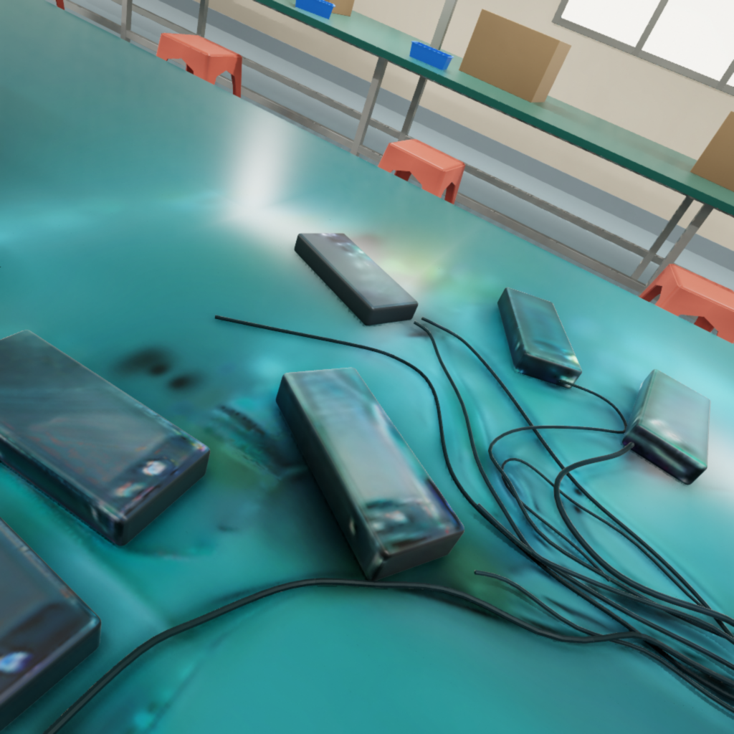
The black power cable @ <376, 584> lies at a distance from the spot at <160, 526> of about 5.1 inches.
The spot at <158, 117> lies at a distance from the power bank @ <322, 405> of about 26.0 inches.
The spot at <278, 353> lies at a distance from the spot at <573, 679> of about 12.3 inches.
